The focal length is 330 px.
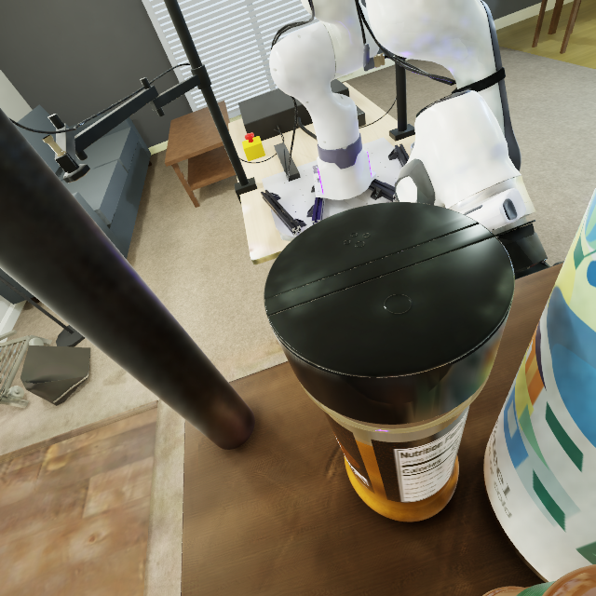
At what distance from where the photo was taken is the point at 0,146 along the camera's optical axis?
80 millimetres

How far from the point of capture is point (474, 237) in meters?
0.073

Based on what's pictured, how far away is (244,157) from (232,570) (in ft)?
4.806

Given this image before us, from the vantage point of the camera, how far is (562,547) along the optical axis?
94mm

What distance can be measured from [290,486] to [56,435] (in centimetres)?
190.7

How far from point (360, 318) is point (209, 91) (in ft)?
3.729

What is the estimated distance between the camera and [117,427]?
1.525m

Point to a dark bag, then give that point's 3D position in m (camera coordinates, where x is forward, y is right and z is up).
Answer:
(78, 376), at (1.718, -1.154, -0.414)

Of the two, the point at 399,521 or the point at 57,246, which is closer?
the point at 57,246

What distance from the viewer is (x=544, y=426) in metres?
0.080

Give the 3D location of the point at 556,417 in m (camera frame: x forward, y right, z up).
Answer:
(0.074, 0.058, -0.027)

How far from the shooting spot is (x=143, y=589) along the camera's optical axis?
109.3 cm

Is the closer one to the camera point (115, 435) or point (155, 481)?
point (155, 481)

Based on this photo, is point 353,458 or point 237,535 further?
point 237,535

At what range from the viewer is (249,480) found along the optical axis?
18.4cm

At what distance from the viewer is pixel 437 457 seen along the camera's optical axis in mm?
101

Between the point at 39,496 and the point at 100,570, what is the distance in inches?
19.19

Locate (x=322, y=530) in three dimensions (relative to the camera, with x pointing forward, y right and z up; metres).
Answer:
(0.160, 0.012, -0.114)
